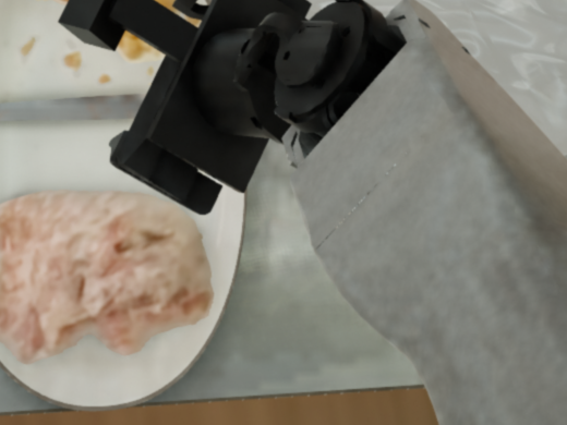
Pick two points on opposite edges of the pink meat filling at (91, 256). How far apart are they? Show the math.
True span ≈ 9.7 cm
Opposite edges: (86, 190), (99, 339)
Span in the image = √((99 - 86)² + (339 - 190)²) = 150 px
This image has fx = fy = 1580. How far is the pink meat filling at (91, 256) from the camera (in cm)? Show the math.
Depth = focal length × true span / span in the image = 1580 × 9.7 / 150 = 102.2 cm
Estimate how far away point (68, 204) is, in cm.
101.9
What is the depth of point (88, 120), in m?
1.04
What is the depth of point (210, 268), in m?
1.02
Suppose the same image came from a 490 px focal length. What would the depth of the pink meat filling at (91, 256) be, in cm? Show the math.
Depth = focal length × true span / span in the image = 490 × 9.7 / 150 = 31.7 cm
